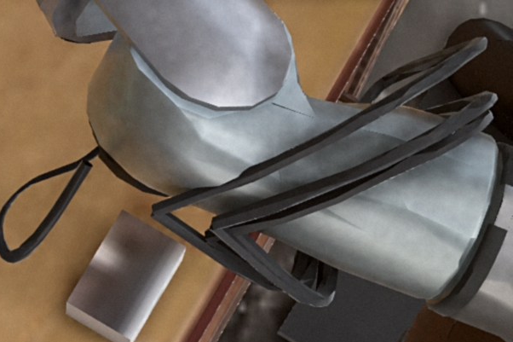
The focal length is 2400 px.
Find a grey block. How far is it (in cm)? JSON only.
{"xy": [131, 275], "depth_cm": 112.5}
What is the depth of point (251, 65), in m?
0.86
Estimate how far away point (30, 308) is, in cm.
116.0
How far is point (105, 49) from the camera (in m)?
1.17
